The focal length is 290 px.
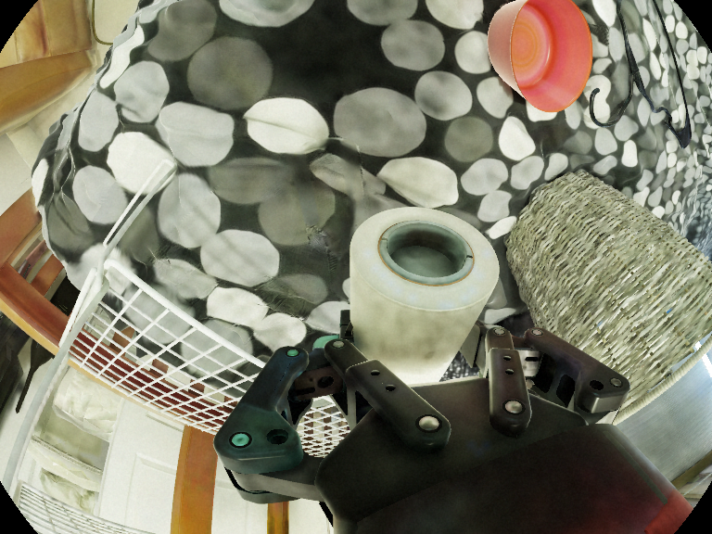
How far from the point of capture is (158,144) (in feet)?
0.832

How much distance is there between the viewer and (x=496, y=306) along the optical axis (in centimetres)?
42.3

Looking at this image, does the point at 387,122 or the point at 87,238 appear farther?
the point at 87,238

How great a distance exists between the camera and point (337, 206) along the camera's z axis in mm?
331

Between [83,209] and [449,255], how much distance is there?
0.462 metres

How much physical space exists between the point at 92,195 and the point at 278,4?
31.8cm

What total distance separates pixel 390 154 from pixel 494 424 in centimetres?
25.3

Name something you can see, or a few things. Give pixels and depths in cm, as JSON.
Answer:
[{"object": "white wire shelf rack", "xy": [105, 260], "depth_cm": 15.4}, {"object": "white lint roller", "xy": [438, 269], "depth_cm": 12.0}, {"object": "polka dot duvet", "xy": [321, 167], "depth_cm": 29.2}]

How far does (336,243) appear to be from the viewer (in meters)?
0.358

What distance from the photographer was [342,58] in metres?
0.201

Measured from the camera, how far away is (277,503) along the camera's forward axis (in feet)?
1.893

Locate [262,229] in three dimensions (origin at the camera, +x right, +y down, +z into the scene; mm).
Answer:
(-106, -43, 314)

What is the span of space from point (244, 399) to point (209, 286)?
336 millimetres

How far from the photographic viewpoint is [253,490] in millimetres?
60

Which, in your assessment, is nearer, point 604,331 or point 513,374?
point 513,374

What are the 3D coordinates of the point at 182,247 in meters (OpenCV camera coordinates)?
(-0.219, -0.025, 0.315)

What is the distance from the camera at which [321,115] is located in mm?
245
